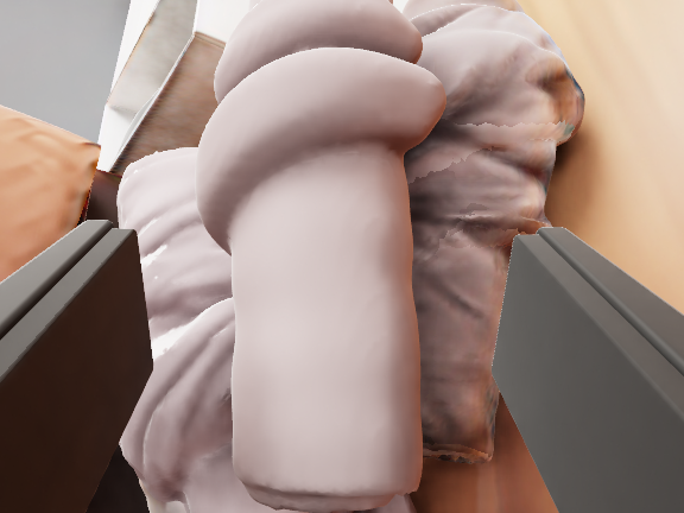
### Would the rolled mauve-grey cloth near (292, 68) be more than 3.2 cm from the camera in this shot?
yes

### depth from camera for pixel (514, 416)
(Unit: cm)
About 7.2 cm from the camera.

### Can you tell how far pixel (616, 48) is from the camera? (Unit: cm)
I'd say 12.6 cm.

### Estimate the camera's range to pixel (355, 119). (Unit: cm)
It's roughly 8.0 cm from the lens.

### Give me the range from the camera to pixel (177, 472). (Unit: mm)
It's 118 mm away.

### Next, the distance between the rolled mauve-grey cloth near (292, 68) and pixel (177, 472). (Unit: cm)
About 8.9 cm, straight-line.

